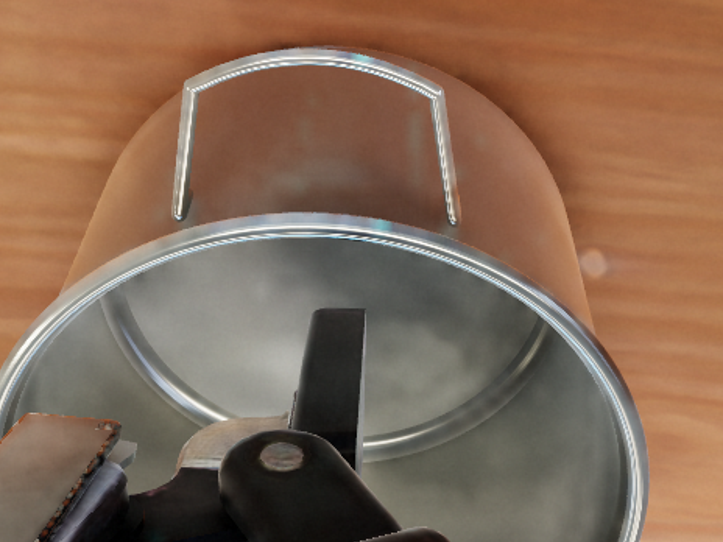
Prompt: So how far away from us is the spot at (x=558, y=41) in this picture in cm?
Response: 20.9 centimeters

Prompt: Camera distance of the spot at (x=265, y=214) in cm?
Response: 15.7 centimeters

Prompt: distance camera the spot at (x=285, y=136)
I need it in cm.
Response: 17.6 centimeters

